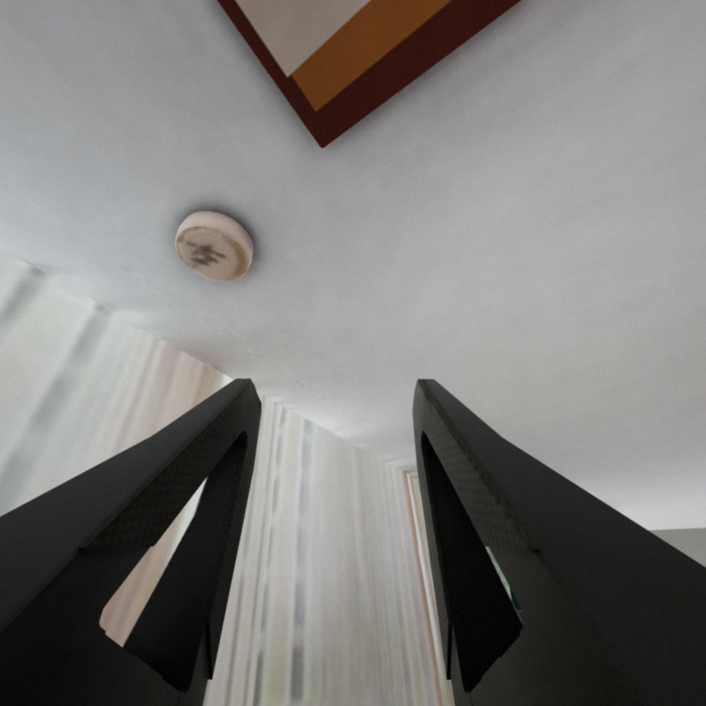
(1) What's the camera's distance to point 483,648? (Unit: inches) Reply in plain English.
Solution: From the lens, point 483,648 is about 2.6 in away.
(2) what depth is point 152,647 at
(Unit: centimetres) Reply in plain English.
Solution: The estimated depth of point 152,647 from the camera is 6.6 cm.
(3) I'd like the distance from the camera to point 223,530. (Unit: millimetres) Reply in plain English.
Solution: The camera sees point 223,530 at a depth of 77 mm.
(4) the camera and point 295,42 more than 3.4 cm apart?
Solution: yes
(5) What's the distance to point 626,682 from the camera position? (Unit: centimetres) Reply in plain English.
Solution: Point 626,682 has a depth from the camera of 2.6 cm.
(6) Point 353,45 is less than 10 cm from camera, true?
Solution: yes
